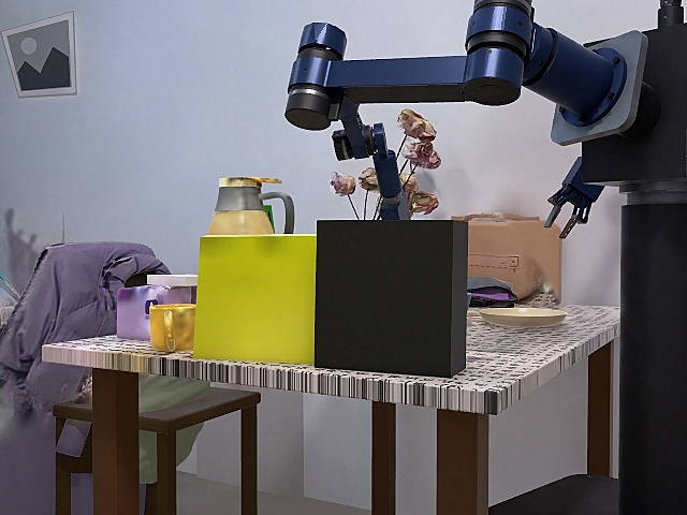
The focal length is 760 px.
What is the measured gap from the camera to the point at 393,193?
160.1 cm

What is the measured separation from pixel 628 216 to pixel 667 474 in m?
0.448

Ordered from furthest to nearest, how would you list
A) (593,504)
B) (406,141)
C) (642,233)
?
(406,141)
(593,504)
(642,233)

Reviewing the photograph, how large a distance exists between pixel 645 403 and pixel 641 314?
0.504 feet

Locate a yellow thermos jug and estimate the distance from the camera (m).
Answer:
(232, 207), 1.375 m

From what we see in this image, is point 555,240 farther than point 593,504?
Yes

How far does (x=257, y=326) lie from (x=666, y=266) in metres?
0.695

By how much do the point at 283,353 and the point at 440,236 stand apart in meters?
0.315

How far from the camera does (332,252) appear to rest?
111.5cm

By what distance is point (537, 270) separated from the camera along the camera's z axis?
7.243ft

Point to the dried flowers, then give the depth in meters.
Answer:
(409, 121), 2.104 meters

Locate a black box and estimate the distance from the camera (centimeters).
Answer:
[379, 324], 108.6 centimeters

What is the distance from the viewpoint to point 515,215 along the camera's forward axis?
89.04 inches

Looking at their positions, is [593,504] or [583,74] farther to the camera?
[593,504]

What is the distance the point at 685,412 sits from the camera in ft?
4.222

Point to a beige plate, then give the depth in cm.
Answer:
(535, 320), 161.5 cm

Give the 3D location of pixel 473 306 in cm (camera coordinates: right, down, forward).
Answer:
(36.6, 13.7, 213.0)

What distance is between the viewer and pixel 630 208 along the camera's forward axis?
1335 mm

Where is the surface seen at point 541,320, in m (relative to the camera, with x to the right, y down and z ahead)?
(0.421, 0.134, 1.617)

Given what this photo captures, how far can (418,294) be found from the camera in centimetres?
106.2

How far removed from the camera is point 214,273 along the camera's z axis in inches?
47.91
